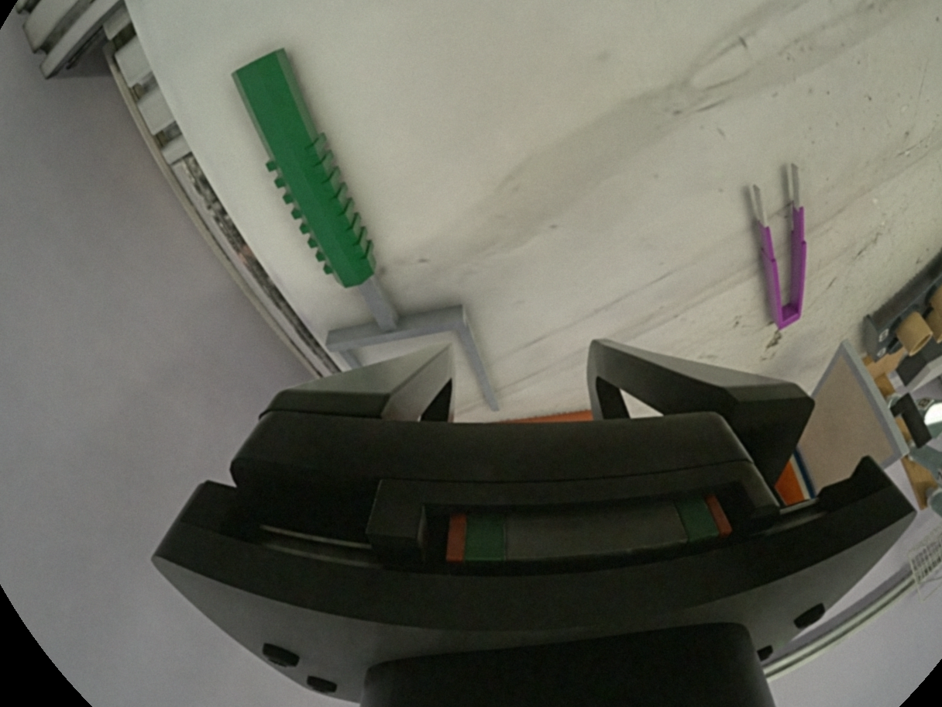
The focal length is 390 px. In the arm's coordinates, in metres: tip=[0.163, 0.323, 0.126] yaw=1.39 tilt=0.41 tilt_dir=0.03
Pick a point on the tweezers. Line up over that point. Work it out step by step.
Tweezers: at (783, 314)
Going straight down, the gripper lands at: (501, 229)
Error right in the image ≈ 0.217 m
Error up in the image ≈ -0.072 m
Image right, in the arm's axes = (cos(yaw), sin(yaw)) = (cos(1.39), sin(1.39)) = (0.180, 0.984)
Image up, in the arm's axes = (-sin(yaw), cos(yaw)) = (-0.984, 0.180)
Move = error right * image right + error up * image up = 0.217 * (0.180, 0.984) + (-0.072) * (-0.984, 0.180) = (0.110, 0.201) m
New position = tip + move = (0.163, 0.323) + (0.110, 0.201) = (0.273, 0.524) m
Distance to move = sqrt(0.110^2 + 0.201^2) = 0.229 m
Lined up to begin with (within 0.02 m)? 0.229 >= 0.02, so no
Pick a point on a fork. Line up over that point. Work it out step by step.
Fork: at (295, 150)
Going straight down, the gripper lands at: (501, 229)
Error right in the image ≈ -0.078 m
Error up in the image ≈ 0.057 m
Image right, in the arm's axes = (cos(yaw), sin(yaw)) = (cos(1.39), sin(1.39)) = (0.180, 0.984)
Image up, in the arm's axes = (-sin(yaw), cos(yaw)) = (-0.984, 0.180)
Move = error right * image right + error up * image up = -0.078 * (0.180, 0.984) + 0.057 * (-0.984, 0.180) = (-0.070, -0.066) m
New position = tip + move = (0.163, 0.323) + (-0.070, -0.066) = (0.093, 0.257) m
Distance to move = sqrt((-0.070)^2 + (-0.066)^2) = 0.096 m
Lined up to begin with (within 0.02 m)? 0.096 >= 0.02, so no
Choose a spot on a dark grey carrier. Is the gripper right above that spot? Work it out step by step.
Dark grey carrier: at (876, 339)
Going straight down, the gripper lands at: (501, 229)
Error right in the image ≈ 0.398 m
Error up in the image ≈ -0.114 m
Image right, in the arm's axes = (cos(yaw), sin(yaw)) = (cos(1.39), sin(1.39)) = (0.180, 0.984)
Image up, in the arm's axes = (-sin(yaw), cos(yaw)) = (-0.984, 0.180)
Move = error right * image right + error up * image up = 0.398 * (0.180, 0.984) + (-0.114) * (-0.984, 0.180) = (0.184, 0.371) m
New position = tip + move = (0.163, 0.323) + (0.184, 0.371) = (0.347, 0.694) m
Distance to move = sqrt(0.184^2 + 0.371^2) = 0.414 m
Lined up (within 0.02 m)? 0.414 >= 0.02, so no
